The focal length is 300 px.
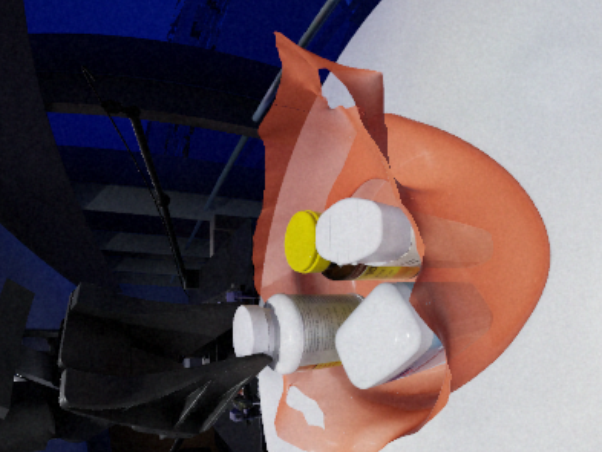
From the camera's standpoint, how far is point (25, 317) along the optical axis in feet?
0.427

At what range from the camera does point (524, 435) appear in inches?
4.84

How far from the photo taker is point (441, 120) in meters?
0.222

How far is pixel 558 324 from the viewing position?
127 mm

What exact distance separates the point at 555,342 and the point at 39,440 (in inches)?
13.92

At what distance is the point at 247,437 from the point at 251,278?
0.366 metres

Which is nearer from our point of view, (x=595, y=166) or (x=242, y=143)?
(x=595, y=166)

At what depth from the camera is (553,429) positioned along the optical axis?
4.22 inches

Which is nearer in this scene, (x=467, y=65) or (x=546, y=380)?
(x=546, y=380)

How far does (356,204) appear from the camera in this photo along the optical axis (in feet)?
0.423

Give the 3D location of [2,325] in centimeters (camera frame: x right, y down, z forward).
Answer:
(-18.3, 5.8, 11.0)

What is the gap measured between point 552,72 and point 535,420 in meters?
0.225

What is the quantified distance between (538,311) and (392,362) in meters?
0.107

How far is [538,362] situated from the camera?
13.3 centimetres

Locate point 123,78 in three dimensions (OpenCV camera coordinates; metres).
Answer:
(-0.692, -0.604, 0.952)

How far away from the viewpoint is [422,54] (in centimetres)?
23.8

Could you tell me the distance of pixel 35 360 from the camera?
129 mm

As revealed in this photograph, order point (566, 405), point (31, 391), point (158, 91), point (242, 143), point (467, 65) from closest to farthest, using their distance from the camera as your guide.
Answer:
point (566, 405)
point (31, 391)
point (467, 65)
point (158, 91)
point (242, 143)

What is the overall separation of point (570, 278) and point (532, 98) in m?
0.118

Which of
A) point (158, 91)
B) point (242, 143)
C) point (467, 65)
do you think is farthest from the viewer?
point (242, 143)

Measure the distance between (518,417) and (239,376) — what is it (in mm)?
188

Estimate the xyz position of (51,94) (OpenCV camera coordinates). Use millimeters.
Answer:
(-929, -527, 781)
